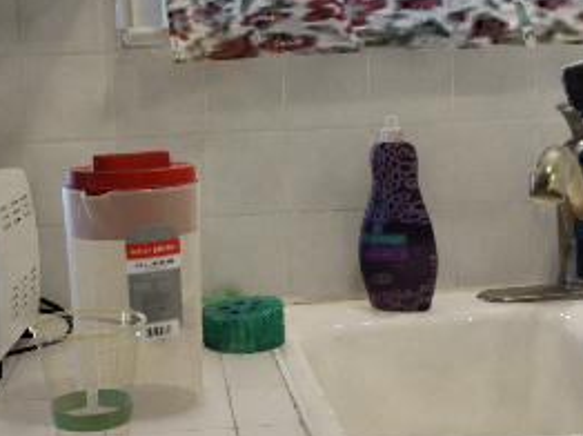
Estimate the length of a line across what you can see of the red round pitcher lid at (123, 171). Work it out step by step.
Real size ≈ 11.3 cm
Endpoints: (69, 178), (195, 164)
Size in the image = √((195 - 69)² + (178 - 164)²) = 127 px
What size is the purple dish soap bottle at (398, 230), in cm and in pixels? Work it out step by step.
Real size ≈ 21.2 cm
Endpoints: (398, 142), (398, 313)
Size in the image = 313 - 142 = 171 px
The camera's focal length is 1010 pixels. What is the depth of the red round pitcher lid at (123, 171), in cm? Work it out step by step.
Depth = focal length · real size / size in the image = 1010 · 11.3 / 127 = 89.9 cm
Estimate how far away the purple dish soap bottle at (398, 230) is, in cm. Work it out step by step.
Depth = focal length · real size / size in the image = 1010 · 21.2 / 171 = 125.2 cm
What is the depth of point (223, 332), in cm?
110.2
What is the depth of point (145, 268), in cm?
87.7
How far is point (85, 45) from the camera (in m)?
1.299
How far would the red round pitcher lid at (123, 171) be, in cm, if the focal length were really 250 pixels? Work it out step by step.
Depth = focal length · real size / size in the image = 250 · 11.3 / 127 = 22.2 cm
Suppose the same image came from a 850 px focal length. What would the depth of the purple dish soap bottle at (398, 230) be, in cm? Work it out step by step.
Depth = focal length · real size / size in the image = 850 · 21.2 / 171 = 105.4 cm
